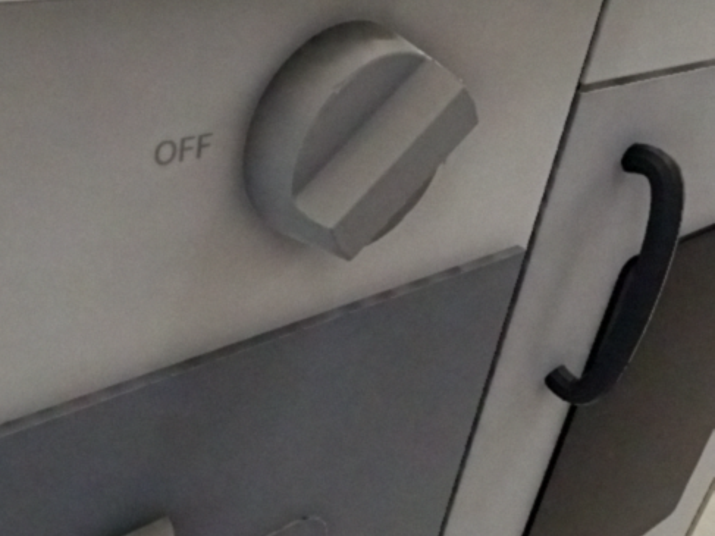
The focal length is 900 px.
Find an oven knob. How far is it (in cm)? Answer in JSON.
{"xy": [350, 178], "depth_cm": 16.4}
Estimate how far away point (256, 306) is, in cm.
19.2
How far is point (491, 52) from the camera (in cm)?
20.1
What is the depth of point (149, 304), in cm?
17.2
